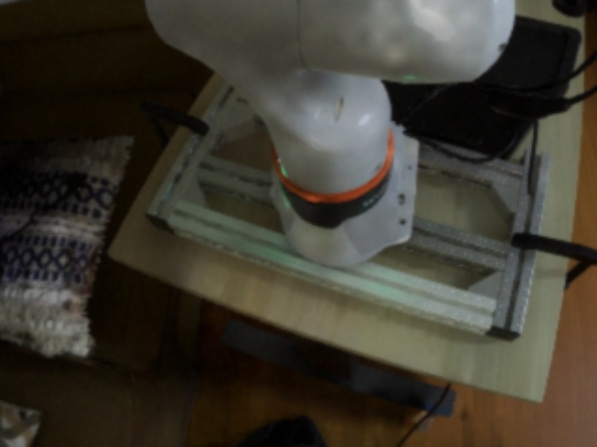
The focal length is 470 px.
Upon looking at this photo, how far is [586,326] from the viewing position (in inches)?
46.66

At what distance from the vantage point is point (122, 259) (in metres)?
0.644

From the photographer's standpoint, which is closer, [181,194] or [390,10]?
[390,10]

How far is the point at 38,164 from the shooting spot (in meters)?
0.893

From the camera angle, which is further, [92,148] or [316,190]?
[92,148]

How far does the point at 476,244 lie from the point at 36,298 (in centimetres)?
72.8

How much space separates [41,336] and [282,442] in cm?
63.7

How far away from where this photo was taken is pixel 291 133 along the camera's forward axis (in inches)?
14.19

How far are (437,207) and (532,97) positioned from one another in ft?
0.989

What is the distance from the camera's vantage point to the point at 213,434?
1.194 meters

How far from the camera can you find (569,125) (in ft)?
2.151

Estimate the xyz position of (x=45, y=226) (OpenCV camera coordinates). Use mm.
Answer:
(-486, 10, 823)

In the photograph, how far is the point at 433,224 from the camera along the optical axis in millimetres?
573

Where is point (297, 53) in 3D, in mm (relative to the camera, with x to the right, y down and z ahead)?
(-2, -105, 280)

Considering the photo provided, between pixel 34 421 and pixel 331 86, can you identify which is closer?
pixel 331 86

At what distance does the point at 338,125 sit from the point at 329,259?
223 millimetres

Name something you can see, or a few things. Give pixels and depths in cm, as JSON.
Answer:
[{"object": "patterned woven furnishing", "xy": [47, 254], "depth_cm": 79.9}]

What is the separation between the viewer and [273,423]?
1164 mm
